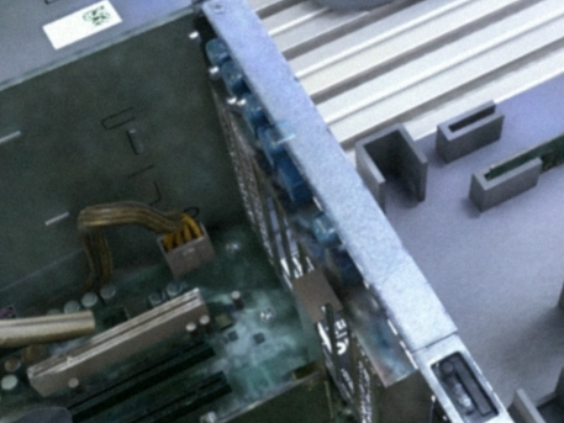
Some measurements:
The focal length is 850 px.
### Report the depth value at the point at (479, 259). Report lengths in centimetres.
43.7 centimetres

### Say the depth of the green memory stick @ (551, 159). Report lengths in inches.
17.7 inches

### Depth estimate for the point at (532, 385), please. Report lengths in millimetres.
400 millimetres

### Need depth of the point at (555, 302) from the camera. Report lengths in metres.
0.420 metres

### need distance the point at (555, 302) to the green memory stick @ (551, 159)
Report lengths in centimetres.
8.0 centimetres

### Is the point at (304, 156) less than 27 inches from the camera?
Yes

